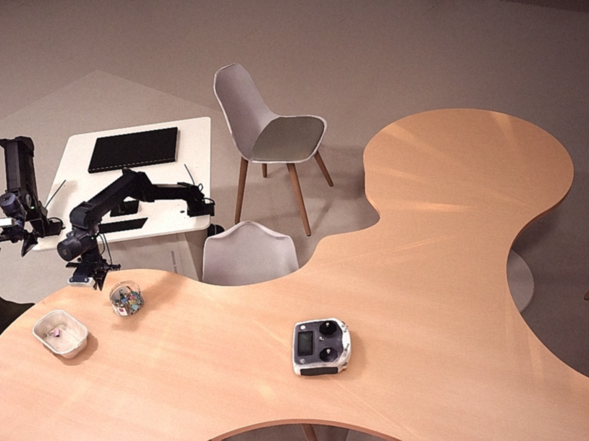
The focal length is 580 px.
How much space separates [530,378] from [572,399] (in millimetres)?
109

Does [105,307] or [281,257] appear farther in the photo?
[281,257]

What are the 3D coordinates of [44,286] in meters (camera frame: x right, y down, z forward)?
(-1.344, 0.355, 3.082)

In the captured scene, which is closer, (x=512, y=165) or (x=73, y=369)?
(x=73, y=369)

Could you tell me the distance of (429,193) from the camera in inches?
85.96

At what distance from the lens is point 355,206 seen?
3.345 metres

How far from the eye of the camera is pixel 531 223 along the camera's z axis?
203.4 centimetres

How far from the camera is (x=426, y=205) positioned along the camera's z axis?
2.131 meters

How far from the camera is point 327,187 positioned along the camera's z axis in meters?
3.503

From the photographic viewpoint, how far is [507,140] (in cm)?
239.6

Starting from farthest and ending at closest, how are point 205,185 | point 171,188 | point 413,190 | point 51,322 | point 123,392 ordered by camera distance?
point 205,185
point 413,190
point 171,188
point 51,322
point 123,392

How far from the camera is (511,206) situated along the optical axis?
2.084m

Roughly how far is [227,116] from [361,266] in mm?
1389

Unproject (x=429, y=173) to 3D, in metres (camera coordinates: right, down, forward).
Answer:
(0.529, -0.187, 2.278)

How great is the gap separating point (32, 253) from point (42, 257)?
3.17 inches

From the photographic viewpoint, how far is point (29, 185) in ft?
6.750

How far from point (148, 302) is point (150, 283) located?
0.084 m
